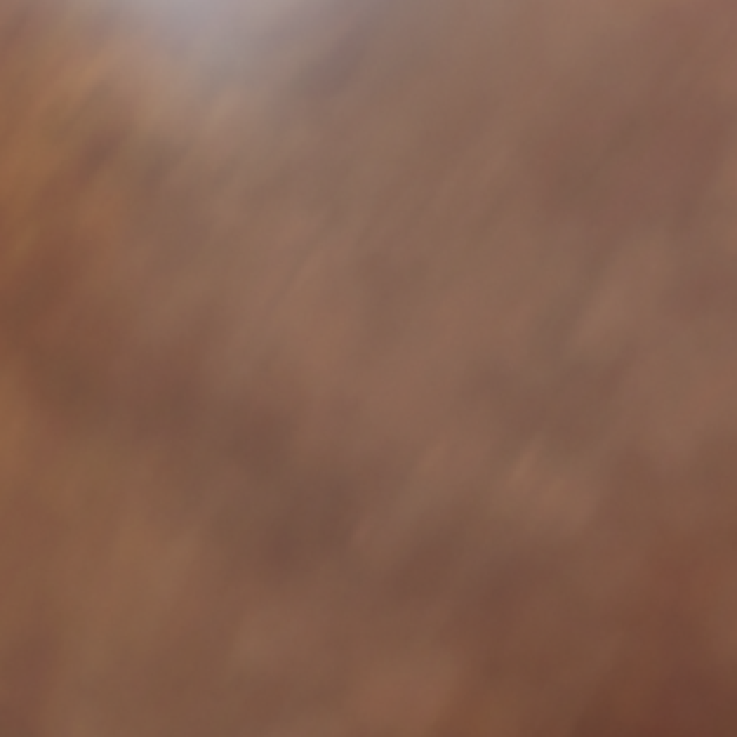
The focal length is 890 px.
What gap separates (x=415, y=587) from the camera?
15.7 centimetres

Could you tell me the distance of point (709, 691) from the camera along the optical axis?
0.462 ft

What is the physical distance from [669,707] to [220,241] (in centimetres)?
12.6

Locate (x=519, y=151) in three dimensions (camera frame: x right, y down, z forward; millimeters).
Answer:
(28, -43, 171)

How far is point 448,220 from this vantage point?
0.560 ft

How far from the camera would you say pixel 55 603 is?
0.174 metres

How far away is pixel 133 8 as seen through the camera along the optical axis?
202 mm

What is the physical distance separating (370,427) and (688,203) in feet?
0.241

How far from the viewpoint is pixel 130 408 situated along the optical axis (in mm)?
178

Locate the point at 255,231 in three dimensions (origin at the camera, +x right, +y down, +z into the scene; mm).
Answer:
(-23, -28, 180)

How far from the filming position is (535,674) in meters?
0.149

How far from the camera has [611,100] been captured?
0.554 feet

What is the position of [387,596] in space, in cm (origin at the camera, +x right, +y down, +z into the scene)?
(0.3, 4.1, 15.8)

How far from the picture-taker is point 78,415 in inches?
7.13
